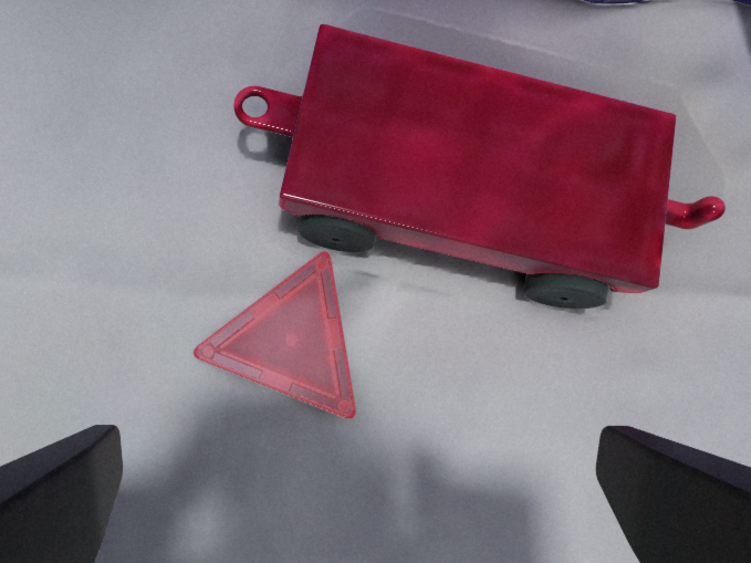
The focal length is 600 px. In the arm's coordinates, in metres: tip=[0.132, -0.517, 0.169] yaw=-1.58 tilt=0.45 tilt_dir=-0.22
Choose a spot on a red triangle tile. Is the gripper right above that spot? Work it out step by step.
Red triangle tile: pixel (303, 361)
Where the gripper would land: (292, 430)
Offset right in the image ≈ 0.004 m
Offset up in the image ≈ 0.029 m
Image right, in the arm's axes = (cos(yaw), sin(yaw)) = (cos(-1.58), sin(-1.58)) = (-0.009, -1.000)
Image up, in the arm's axes = (-sin(yaw), cos(yaw)) = (1.000, -0.009)
Move = offset right × image right + offset up × image up = 0.004 × (-0.009, -1.000) + 0.029 × (1.000, -0.009) = (0.029, -0.004) m
New position = tip + move = (0.132, -0.517) + (0.029, -0.004) = (0.161, -0.521) m
Distance to move = √(0.029² + (-0.004)²) = 0.029 m
Lined up (within 0.02 m)? 0.029 ≥ 0.02, so no
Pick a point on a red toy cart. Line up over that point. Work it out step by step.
Red toy cart: pixel (365, 108)
Where the gripper would land: (292, 430)
Offset right in the image ≈ 0.025 m
Offset up in the image ≈ 0.125 m
Image right, in the arm's axes = (cos(yaw), sin(yaw)) = (cos(-1.58), sin(-1.58)) = (-0.009, -1.000)
Image up, in the arm's axes = (-sin(yaw), cos(yaw)) = (1.000, -0.009)
Move = offset right × image right + offset up × image up = 0.025 × (-0.009, -1.000) + 0.125 × (1.000, -0.009) = (0.125, -0.026) m
New position = tip + move = (0.132, -0.517) + (0.125, -0.026) = (0.257, -0.543) m
Distance to move = √(0.125² + (-0.026)²) = 0.128 m
Lined up before moving (within 0.02 m)? 0.128 ≥ 0.02, so no
